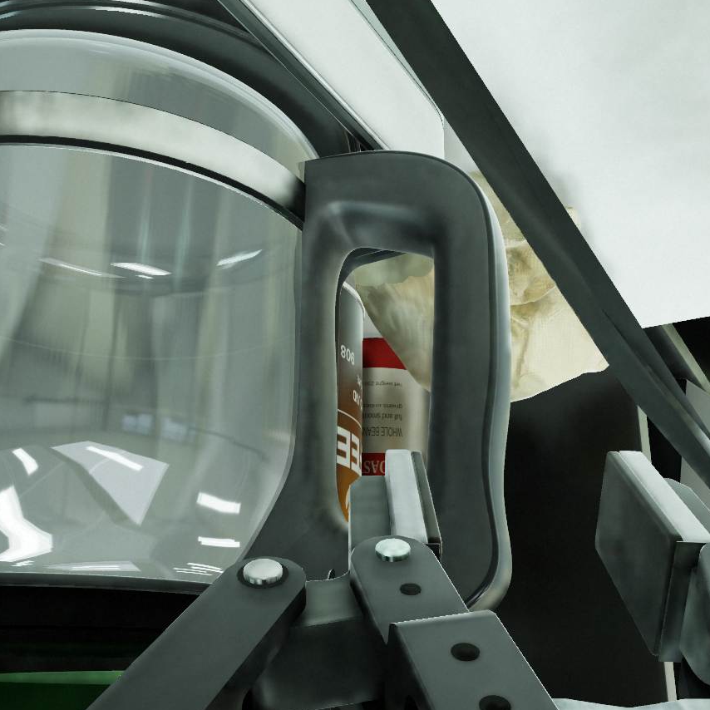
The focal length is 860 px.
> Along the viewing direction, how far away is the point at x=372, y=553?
12.2 centimetres
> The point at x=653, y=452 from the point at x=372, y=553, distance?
95.5 centimetres
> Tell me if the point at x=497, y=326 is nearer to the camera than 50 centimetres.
Yes
